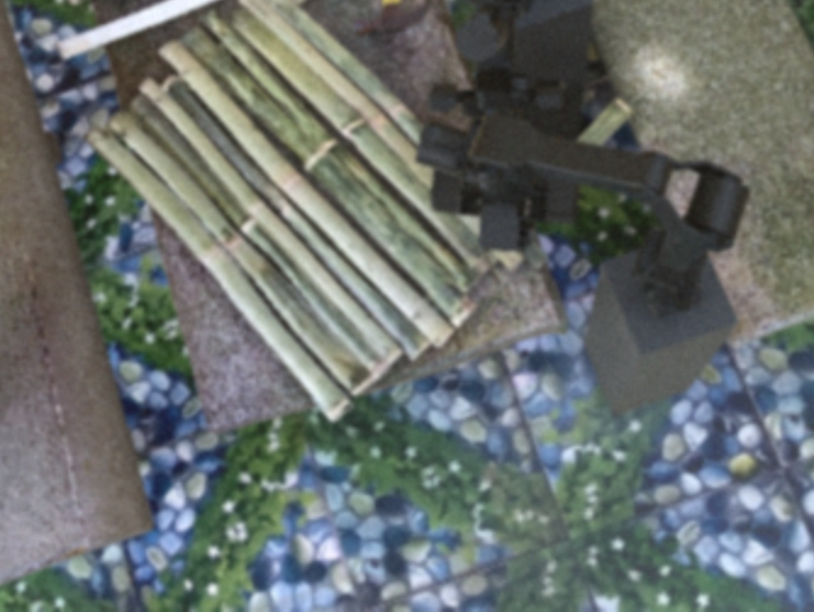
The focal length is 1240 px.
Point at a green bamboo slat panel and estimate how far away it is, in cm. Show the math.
Location: (188, 57)
Edges: (214, 10), (451, 334)
Size in the image = √((451 - 214)² + (334 - 10)²) = 401 px
Real size ≈ 62.4 cm
Depth = focal length × real size / size in the image = 1240 × 62.4 / 401 = 193.0 cm
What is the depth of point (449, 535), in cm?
222.5
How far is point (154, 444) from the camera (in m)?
2.371
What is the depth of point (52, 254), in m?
2.129
